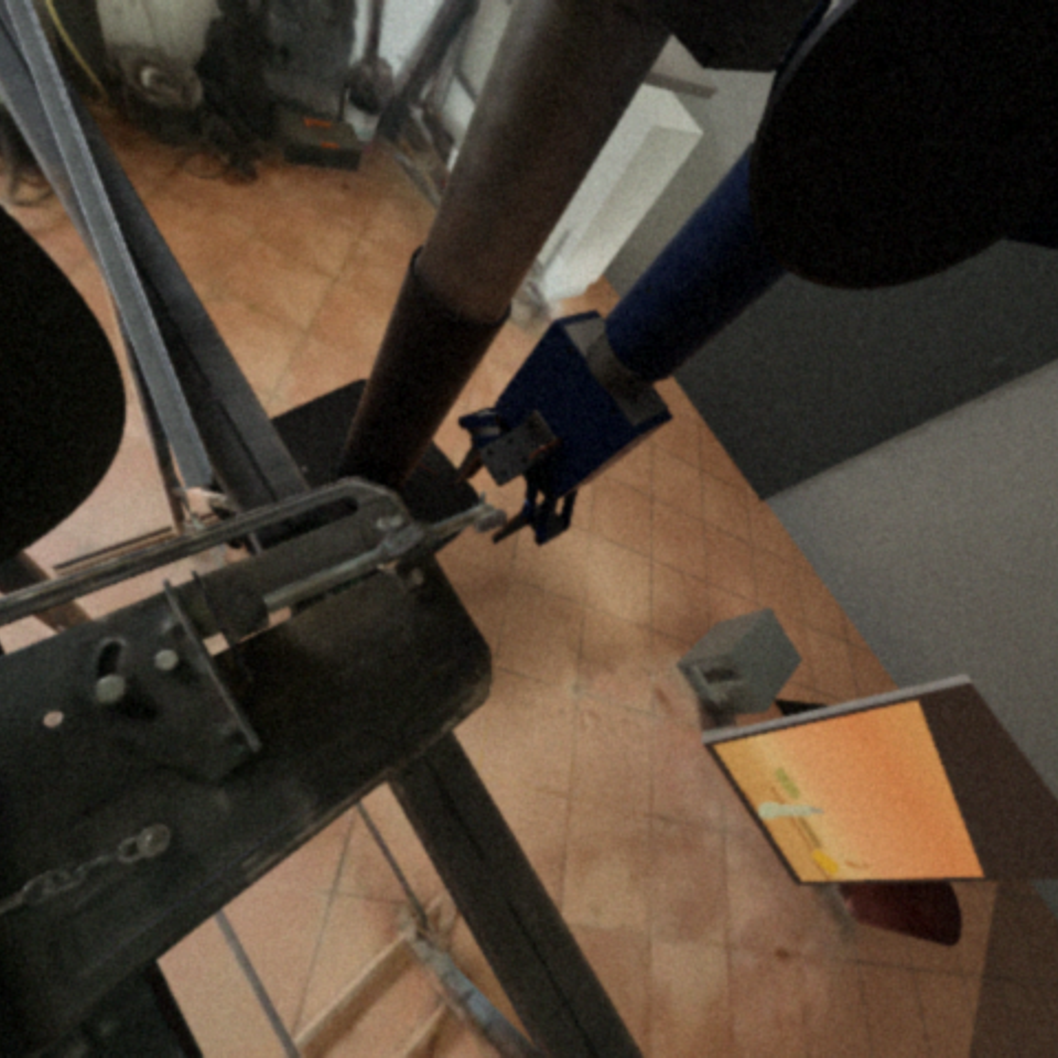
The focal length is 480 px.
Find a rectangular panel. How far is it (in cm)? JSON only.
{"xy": [865, 759], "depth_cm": 148.2}
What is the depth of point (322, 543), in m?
0.407
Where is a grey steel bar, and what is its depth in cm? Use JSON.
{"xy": [199, 466], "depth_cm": 44.0}
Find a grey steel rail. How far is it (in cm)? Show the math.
Position in the image: (497, 882)
Edge pixels: (474, 937), (548, 893)
Apparent size = √((548 − 474)² + (937 − 893)²) = 86 px
Actual size ≈ 7.2 cm
Depth = focal length × actual size / apparent size = 480 × 7.2 / 86 = 40.2 cm
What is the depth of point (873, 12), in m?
0.095
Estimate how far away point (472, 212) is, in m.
0.548
